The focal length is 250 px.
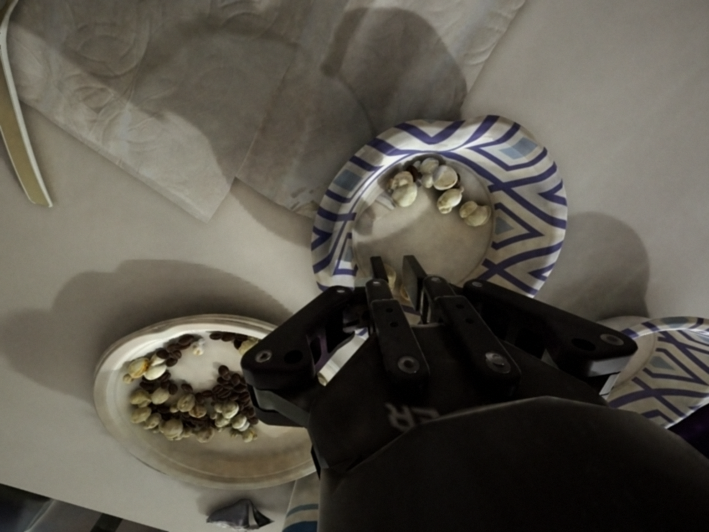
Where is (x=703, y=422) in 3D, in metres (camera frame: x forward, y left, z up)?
(0.529, -0.748, -0.336)

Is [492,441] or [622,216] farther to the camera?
[622,216]

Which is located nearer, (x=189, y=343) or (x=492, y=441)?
(x=492, y=441)

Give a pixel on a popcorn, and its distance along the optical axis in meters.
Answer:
(401,186), 0.150 meters

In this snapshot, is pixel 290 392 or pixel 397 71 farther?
pixel 397 71

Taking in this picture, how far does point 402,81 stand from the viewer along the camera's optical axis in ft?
0.458

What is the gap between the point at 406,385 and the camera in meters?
0.065

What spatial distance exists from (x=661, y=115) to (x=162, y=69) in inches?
11.63

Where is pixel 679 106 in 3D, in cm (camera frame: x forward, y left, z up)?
(15.2, -20.1, 9.9)

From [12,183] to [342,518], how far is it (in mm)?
259

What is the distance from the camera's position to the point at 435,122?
118 mm

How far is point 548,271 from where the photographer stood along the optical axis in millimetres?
154

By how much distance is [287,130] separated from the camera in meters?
0.145

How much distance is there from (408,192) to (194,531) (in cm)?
51.2

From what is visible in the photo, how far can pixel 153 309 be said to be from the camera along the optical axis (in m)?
0.195

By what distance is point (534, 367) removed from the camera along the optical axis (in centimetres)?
7.7

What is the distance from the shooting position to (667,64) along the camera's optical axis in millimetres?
143

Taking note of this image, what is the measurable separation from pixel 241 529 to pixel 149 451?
0.628 feet
